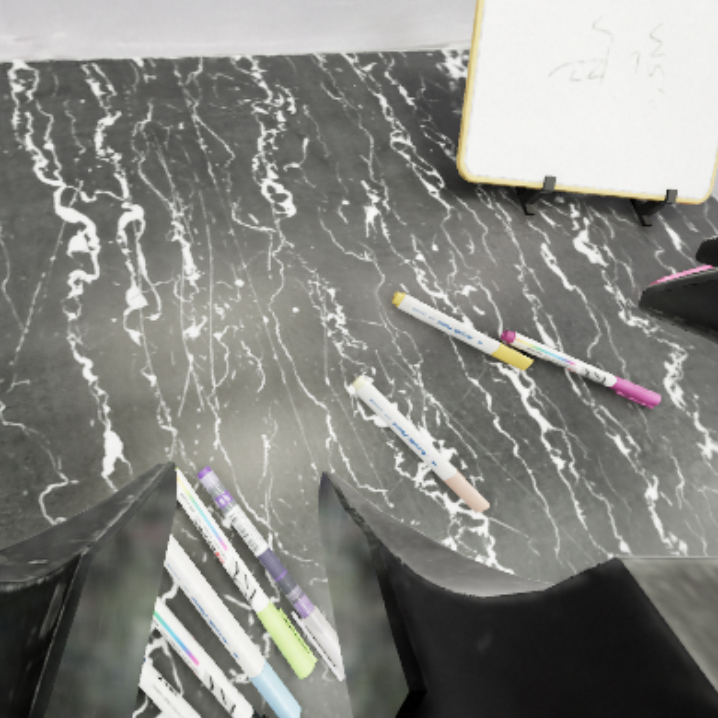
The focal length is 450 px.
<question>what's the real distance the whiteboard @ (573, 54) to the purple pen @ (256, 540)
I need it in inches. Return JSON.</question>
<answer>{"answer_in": 20.0}</answer>
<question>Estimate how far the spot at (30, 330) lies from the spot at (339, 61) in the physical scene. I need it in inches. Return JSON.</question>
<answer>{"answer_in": 16.9}</answer>
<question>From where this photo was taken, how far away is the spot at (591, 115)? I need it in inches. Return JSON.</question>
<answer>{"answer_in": 19.4}</answer>
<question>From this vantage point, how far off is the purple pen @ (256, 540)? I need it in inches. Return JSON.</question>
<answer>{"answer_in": 10.7}</answer>
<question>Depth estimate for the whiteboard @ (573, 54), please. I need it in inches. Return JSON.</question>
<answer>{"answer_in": 18.5}</answer>
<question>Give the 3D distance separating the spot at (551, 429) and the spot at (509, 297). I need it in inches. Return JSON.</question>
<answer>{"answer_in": 4.7}</answer>
